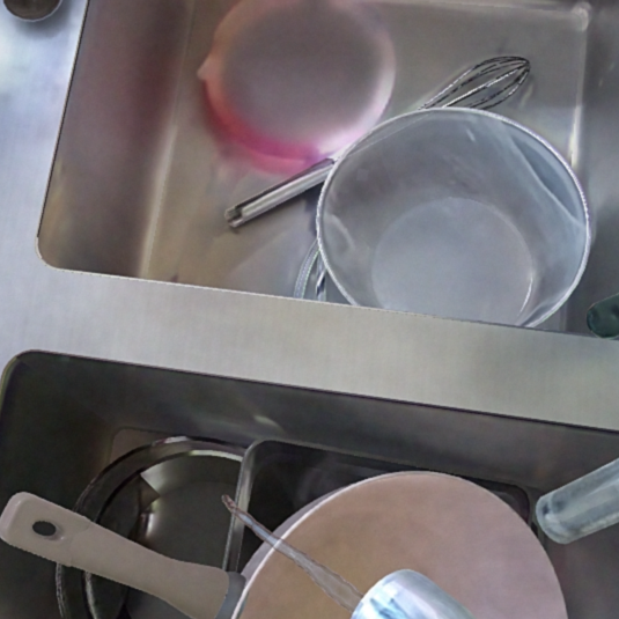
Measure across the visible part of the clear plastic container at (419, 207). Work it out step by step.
Real size: about 23.7 cm
Opposite edges: (320, 195), (590, 228)
Apparent size = sqrt((590 - 320)^2 + (228 - 195)^2) = 272 px
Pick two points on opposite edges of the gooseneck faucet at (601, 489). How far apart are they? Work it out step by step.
Real size: about 1.8 cm
Opposite edges: (592, 472), (618, 521)
Apparent size = sqrt((618 - 592)^2 + (521 - 472)^2) = 55 px
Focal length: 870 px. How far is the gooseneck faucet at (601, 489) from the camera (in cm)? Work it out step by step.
Distance from the camera = focal length * real size / apparent size = 870 * 1.8 / 55 = 28.5 cm
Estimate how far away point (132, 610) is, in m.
0.775
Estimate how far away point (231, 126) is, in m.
0.955
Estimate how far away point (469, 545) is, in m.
0.731
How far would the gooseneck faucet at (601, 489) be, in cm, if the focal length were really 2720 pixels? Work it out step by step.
Distance from the camera = focal length * real size / apparent size = 2720 * 1.8 / 55 = 89.0 cm
